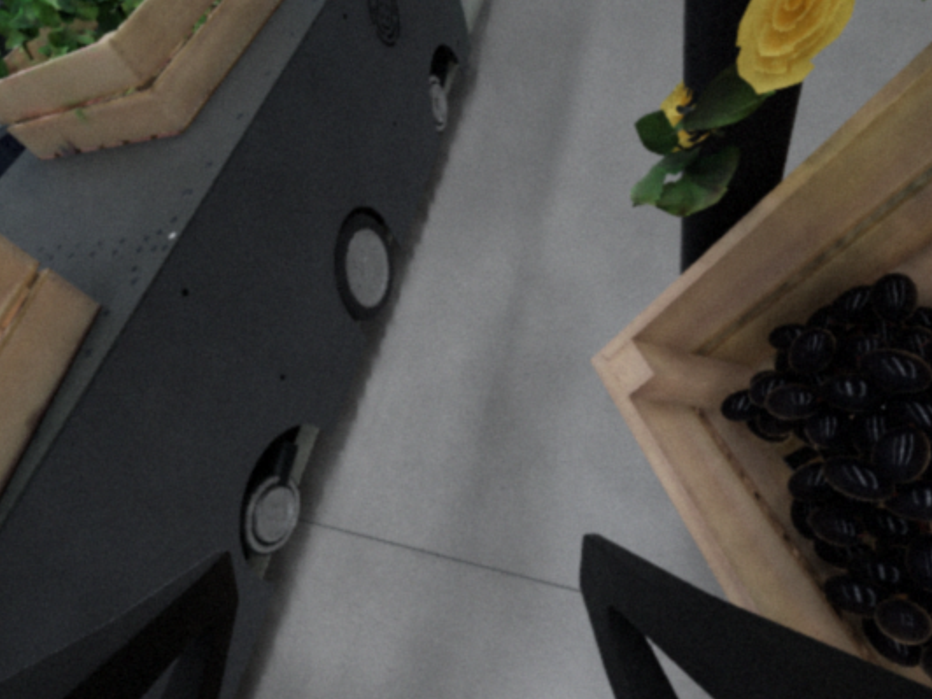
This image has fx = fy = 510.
hey which is nearer the gripper tips, pixel (783, 48) or pixel (876, 563)? Reply in plain English.

closer: pixel (783, 48)

What is the separation between the fingertips and pixel (787, 561)? Use cm. Reply in plain English.

Looks like 24.6 centimetres.

